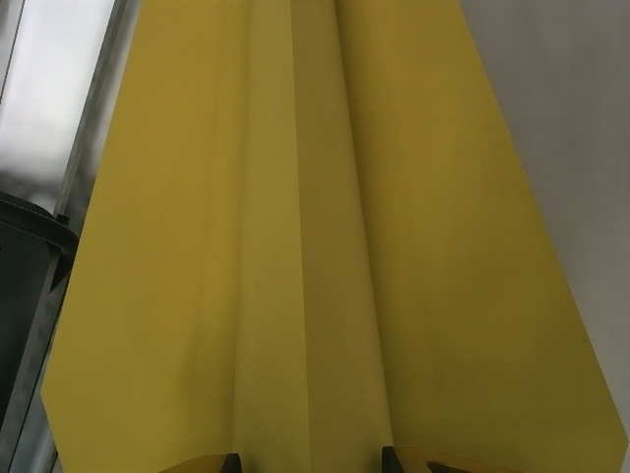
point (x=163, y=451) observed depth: 11.3 cm.
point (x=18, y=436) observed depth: 21.8 cm.
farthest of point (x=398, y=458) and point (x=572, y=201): Point (x=572, y=201).
